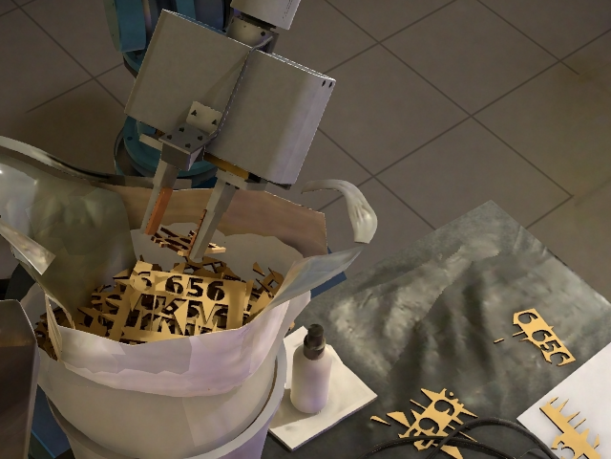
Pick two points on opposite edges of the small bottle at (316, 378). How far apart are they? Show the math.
Real span ≈ 3.5 cm
Opposite edges: (292, 377), (330, 380)
Span in pixels = sqrt((330 - 292)^2 + (380 - 377)^2) = 38 px
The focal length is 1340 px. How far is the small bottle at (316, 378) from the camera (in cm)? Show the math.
Distance from the camera = focal length * real span / span in pixels = 1340 * 3.5 / 38 = 123.4 cm
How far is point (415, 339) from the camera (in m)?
1.340
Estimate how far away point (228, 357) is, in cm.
101.4
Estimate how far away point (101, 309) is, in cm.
109.1
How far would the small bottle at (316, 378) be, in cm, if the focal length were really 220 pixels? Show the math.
Distance from the camera = focal length * real span / span in pixels = 220 * 3.5 / 38 = 20.3 cm
